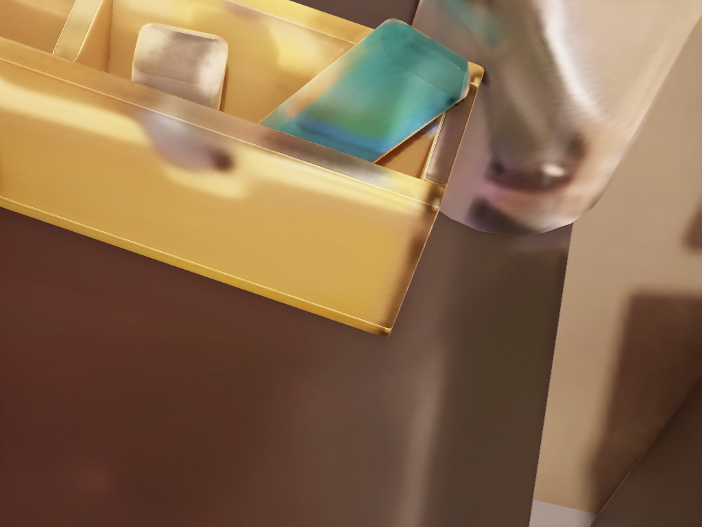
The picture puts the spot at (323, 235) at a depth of 43.9 cm.
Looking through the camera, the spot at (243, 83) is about 45.5 cm away.
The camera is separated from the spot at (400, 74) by 41.5 cm.
